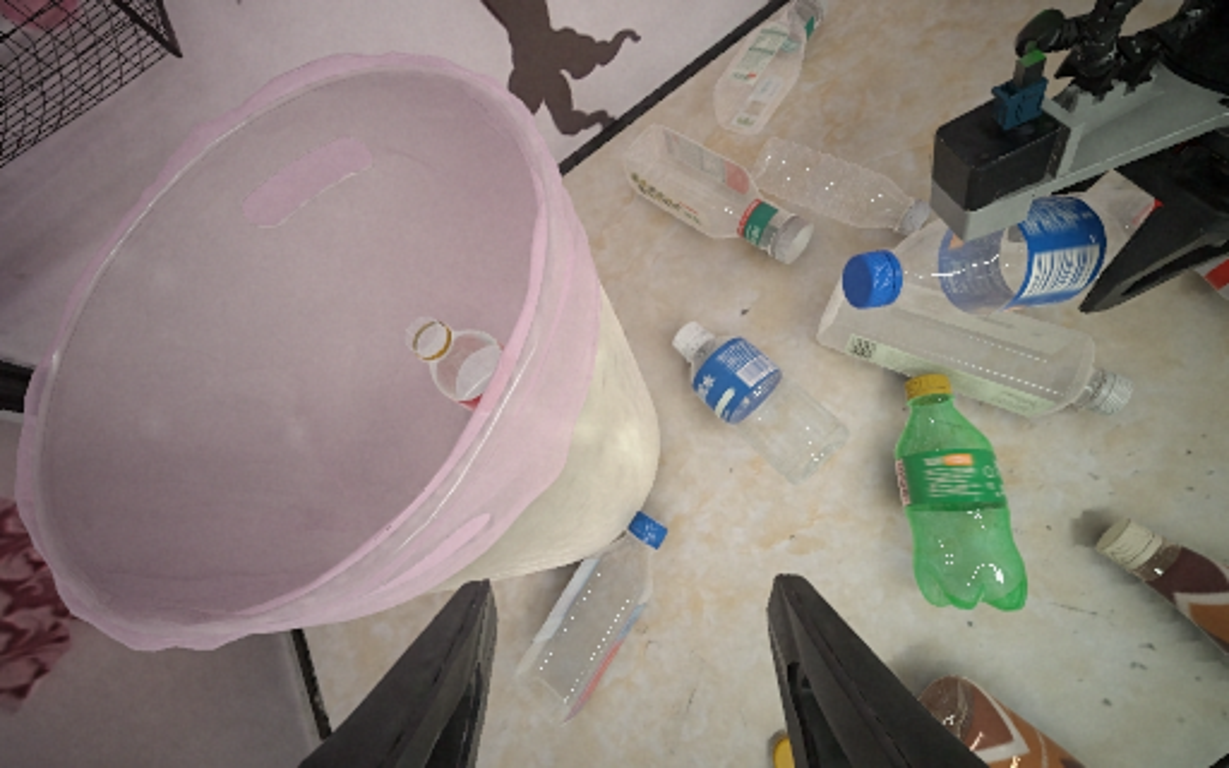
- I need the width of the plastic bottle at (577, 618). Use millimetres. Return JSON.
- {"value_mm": 56}
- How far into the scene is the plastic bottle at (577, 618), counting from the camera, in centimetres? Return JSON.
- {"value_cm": 35.4}
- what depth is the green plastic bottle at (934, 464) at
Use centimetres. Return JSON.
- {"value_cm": 32.2}
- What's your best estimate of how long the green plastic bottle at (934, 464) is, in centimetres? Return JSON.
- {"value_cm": 14.4}
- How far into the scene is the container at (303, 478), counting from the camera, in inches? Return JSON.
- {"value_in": 12.2}
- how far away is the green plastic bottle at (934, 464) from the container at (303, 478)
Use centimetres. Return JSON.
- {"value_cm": 41.8}
